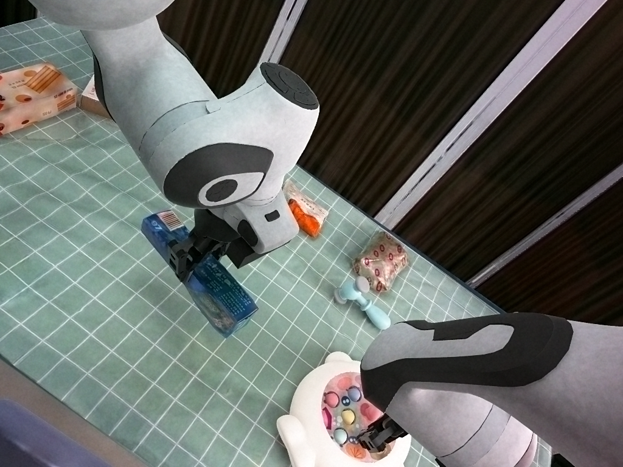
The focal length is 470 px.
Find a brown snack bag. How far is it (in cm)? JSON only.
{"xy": [382, 266], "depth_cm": 99.2}
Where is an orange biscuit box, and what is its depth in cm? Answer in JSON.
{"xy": [25, 109], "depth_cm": 82.2}
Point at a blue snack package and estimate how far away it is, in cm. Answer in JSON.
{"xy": [233, 298], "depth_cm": 65.9}
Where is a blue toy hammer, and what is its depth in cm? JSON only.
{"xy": [383, 319], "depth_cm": 92.0}
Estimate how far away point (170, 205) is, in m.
0.89
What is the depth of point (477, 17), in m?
0.94
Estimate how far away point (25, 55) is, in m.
0.95
